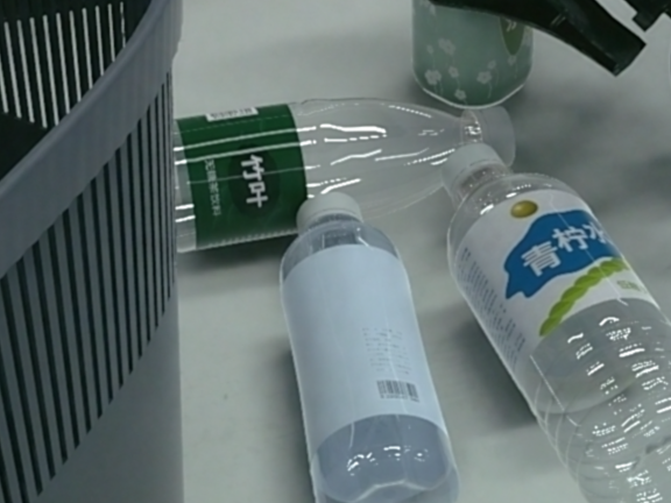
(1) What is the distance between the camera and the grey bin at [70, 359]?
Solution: approximately 33.8 cm
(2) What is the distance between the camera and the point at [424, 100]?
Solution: approximately 78.1 cm
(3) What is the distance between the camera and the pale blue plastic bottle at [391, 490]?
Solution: approximately 55.2 cm
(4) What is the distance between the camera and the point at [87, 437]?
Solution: approximately 36.5 cm
